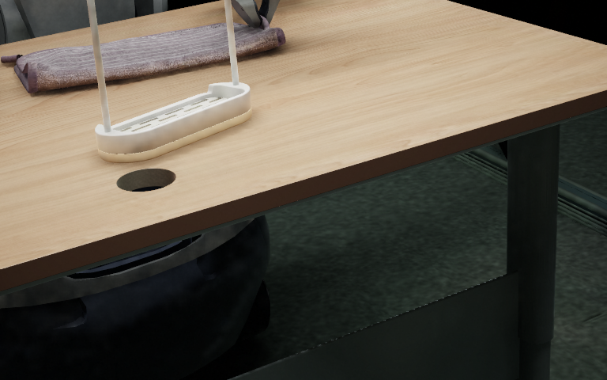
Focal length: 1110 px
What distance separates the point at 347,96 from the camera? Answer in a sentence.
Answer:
The point at 347,96 sits about 109.3 centimetres away.
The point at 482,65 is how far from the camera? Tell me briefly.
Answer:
Roughly 115.6 centimetres from the viewpoint.
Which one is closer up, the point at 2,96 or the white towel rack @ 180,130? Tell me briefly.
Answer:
Should be the white towel rack @ 180,130.
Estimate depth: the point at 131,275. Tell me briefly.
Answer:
About 157.1 centimetres.
